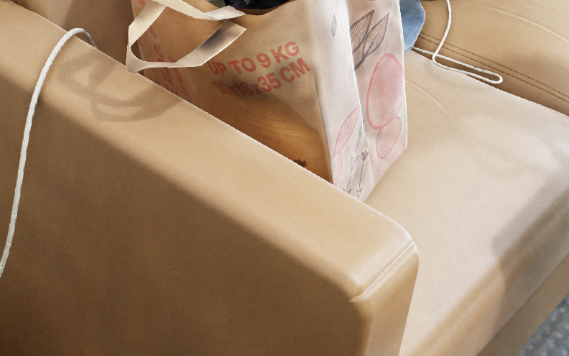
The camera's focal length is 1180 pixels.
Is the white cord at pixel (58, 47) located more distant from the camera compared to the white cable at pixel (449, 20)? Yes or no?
No
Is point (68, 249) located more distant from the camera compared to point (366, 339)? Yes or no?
Yes
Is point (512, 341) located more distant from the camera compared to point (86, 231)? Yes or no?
Yes
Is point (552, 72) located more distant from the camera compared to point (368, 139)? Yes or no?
Yes
